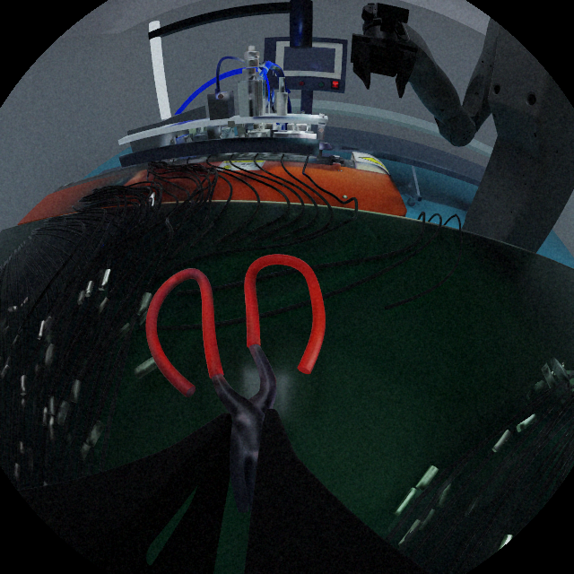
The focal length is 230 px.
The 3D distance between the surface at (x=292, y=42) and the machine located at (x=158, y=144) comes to 352 mm.
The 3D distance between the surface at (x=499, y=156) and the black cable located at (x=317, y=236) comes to 563 mm.
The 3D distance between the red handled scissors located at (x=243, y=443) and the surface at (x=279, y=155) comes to 468 mm.
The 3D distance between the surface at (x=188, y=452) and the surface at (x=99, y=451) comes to 138 mm.
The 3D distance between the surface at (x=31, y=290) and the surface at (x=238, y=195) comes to 308 mm.
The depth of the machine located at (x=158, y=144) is 396 mm.
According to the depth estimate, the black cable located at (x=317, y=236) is 207 mm from the camera.
